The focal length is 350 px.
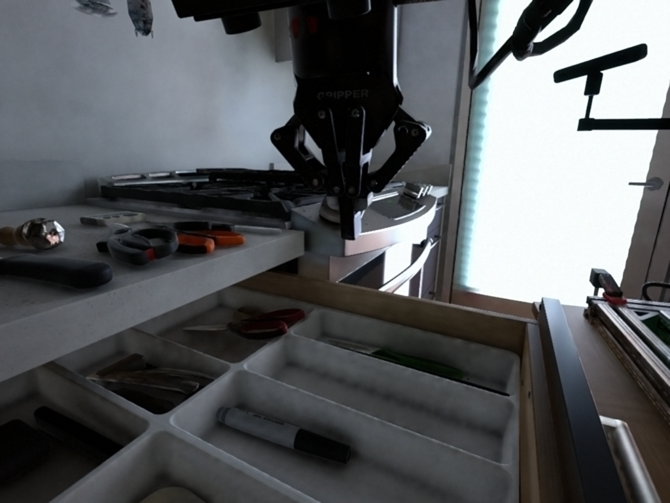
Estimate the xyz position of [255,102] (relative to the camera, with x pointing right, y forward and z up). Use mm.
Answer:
(-312, 1358, 584)

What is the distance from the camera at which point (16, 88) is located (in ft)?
2.355

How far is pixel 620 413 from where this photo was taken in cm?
36.1

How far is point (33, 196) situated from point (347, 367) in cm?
78.5

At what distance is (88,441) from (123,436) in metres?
0.026

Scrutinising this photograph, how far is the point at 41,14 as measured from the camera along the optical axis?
738mm

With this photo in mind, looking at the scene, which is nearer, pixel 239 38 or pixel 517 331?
pixel 517 331

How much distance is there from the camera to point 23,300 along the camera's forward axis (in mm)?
273

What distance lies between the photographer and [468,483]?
277 mm

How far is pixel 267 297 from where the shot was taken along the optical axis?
58.5 cm

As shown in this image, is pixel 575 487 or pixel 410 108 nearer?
pixel 575 487

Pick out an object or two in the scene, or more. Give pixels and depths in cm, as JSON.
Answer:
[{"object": "black handled knife", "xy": [76, 278], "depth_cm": 28.7}, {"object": "marker", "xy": [328, 446], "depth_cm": 31.1}]

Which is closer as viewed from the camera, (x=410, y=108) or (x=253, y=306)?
(x=253, y=306)

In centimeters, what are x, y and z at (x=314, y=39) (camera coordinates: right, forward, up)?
(-1.3, 21.8, 13.3)

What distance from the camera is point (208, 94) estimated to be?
115.2 centimetres

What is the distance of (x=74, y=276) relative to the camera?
0.943ft

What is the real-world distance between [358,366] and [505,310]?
1.718m

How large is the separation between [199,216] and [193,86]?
660 mm
